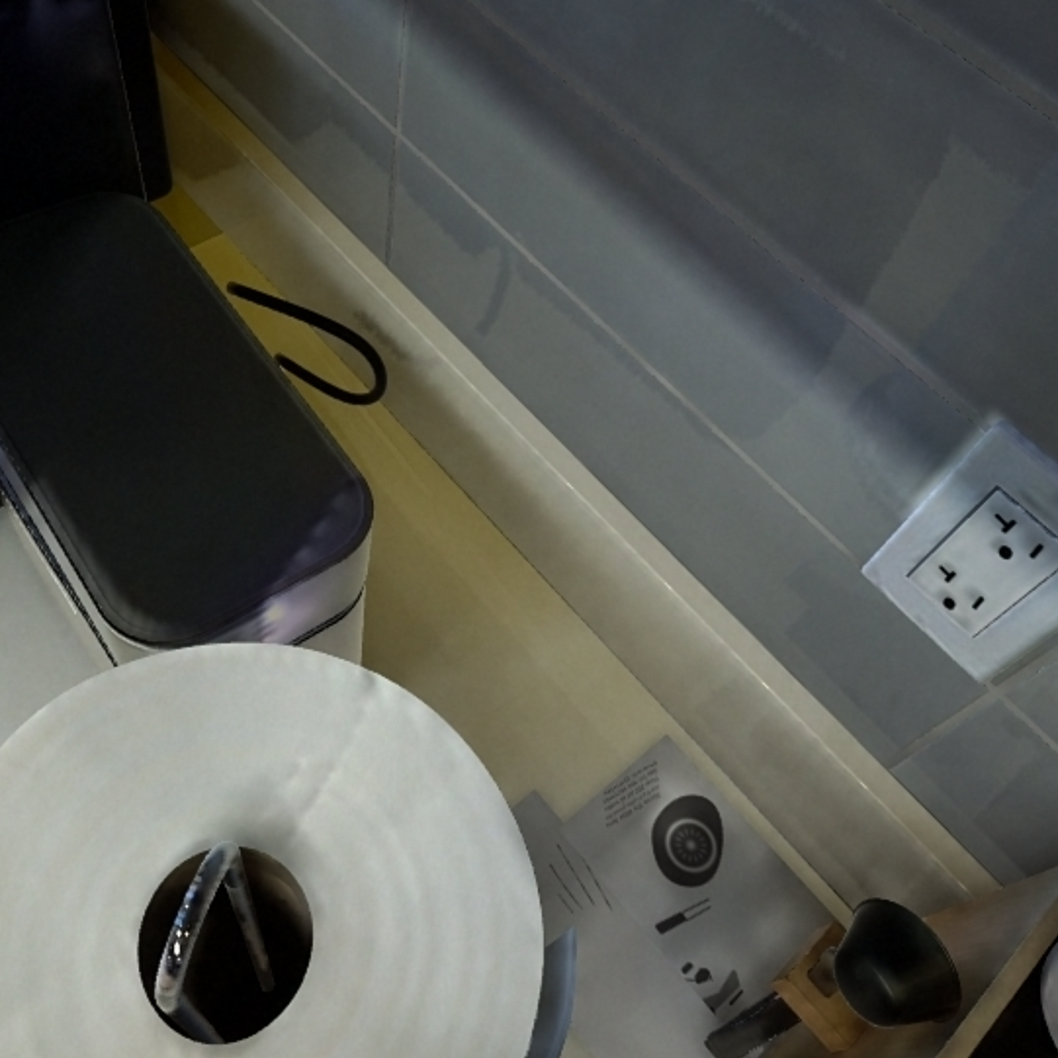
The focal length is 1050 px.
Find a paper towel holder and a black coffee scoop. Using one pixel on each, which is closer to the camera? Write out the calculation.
Paper towel holder: at (173, 976), depth ≈ 21.4 cm
Black coffee scoop: at (906, 976), depth ≈ 36.7 cm
Comparison: 21.4 < 36.7
Answer: paper towel holder
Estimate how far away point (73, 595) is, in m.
0.445
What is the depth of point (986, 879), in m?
0.498
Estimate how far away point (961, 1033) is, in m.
0.366
